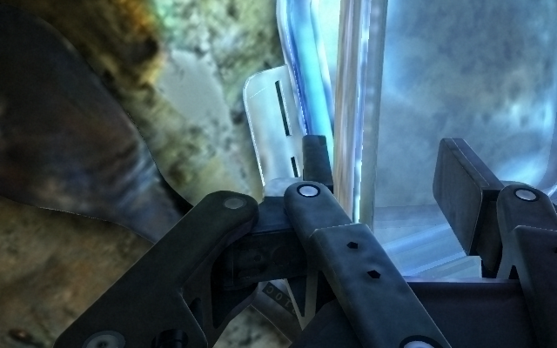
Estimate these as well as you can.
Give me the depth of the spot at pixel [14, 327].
approx. 0.219 m
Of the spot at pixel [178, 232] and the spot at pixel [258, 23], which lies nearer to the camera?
the spot at pixel [178, 232]
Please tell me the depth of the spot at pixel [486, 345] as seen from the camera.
approx. 0.082 m
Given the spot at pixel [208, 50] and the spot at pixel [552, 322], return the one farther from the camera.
the spot at pixel [208, 50]
